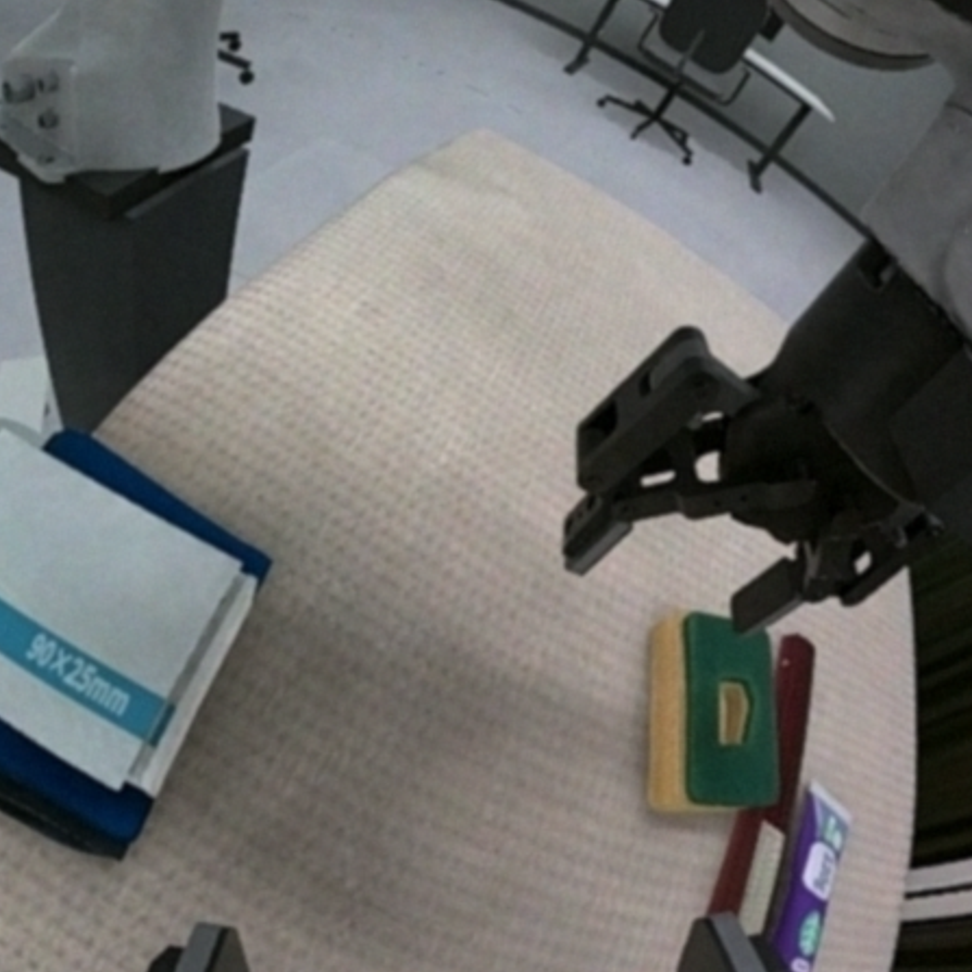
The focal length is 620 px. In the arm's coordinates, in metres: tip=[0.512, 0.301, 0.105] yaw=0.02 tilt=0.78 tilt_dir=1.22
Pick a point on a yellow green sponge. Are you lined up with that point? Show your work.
Yellow green sponge: at (727, 768)
Where the gripper would land, going straight down: (329, 886)
Gap right in the picture ≈ 0.192 m
Gap up in the picture ≈ 0.046 m
Picture right, in the arm's axes = (cos(yaw), sin(yaw)) = (cos(0.02), sin(0.02)) = (1.000, 0.020)
Picture up, in the arm's axes = (-sin(yaw), cos(yaw)) = (-0.020, 1.000)
Move = gap right × picture right + gap up × picture up = 0.192 × (1.000, 0.020) + 0.046 × (-0.020, 1.000) = (0.191, 0.050) m
Target = tip + move = (0.512, 0.301) + (0.191, 0.050) = (0.703, 0.351) m
Distance to move = √(0.191² + 0.050²) = 0.197 m
Lined up (within 0.02 m)? 0.197 ≥ 0.02, so no
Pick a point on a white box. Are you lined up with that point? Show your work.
White box: at (103, 692)
Where the gripper would land, going straight down: (329, 886)
Gap right in the picture ≈ -0.092 m
Gap up in the picture ≈ 0.062 m
Picture right, in the arm's axes = (cos(yaw), sin(yaw)) = (cos(0.02), sin(0.02)) = (1.000, 0.020)
Picture up, in the arm's axes = (-sin(yaw), cos(yaw)) = (-0.020, 1.000)
Move = gap right × picture right + gap up × picture up = -0.092 × (1.000, 0.020) + 0.062 × (-0.020, 1.000) = (-0.093, 0.060) m
Target = tip + move = (0.512, 0.301) + (-0.093, 0.060) = (0.419, 0.361) m
Distance to move = √((-0.093)² + 0.060²) = 0.111 m
Lined up (within 0.02 m)? 0.111 ≥ 0.02, so no
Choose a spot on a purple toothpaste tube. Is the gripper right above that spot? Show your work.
Purple toothpaste tube: at (807, 894)
Where the gripper would land, going straight down: (329, 886)
Gap right in the picture ≈ 0.261 m
Gap up in the picture ≈ -0.034 m
Picture right, in the arm's axes = (cos(yaw), sin(yaw)) = (cos(0.02), sin(0.02)) = (1.000, 0.020)
Picture up, in the arm's axes = (-sin(yaw), cos(yaw)) = (-0.020, 1.000)
Move = gap right × picture right + gap up × picture up = 0.261 × (1.000, 0.020) + (-0.034) × (-0.020, 1.000) = (0.262, -0.029) m
Target = tip + move = (0.512, 0.301) + (0.262, -0.029) = (0.774, 0.272) m
Distance to move = √(0.262² + (-0.029)²) = 0.264 m
Lined up (within 0.02 m)? 0.264 ≥ 0.02, so no
